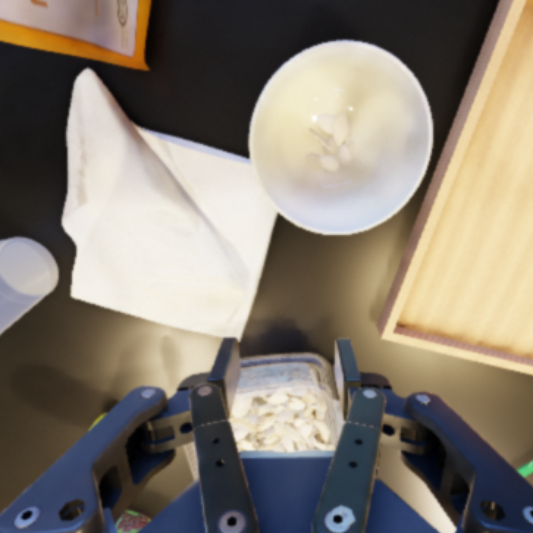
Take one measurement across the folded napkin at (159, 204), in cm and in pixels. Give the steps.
Actual size ≈ 17.3 cm
Opposite edges: (69, 181), (271, 234)
Size in pixels = √((271 − 69)² + (234 − 181)²) = 209 px
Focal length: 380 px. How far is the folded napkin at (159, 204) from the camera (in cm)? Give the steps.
Depth = focal length × actual size / size in pixels = 380 × 17.3 / 209 = 31.5 cm
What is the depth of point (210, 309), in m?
0.36
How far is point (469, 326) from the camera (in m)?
0.35
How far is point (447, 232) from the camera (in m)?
0.32
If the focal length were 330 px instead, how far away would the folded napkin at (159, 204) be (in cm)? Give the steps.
Depth = focal length × actual size / size in pixels = 330 × 17.3 / 209 = 27.3 cm
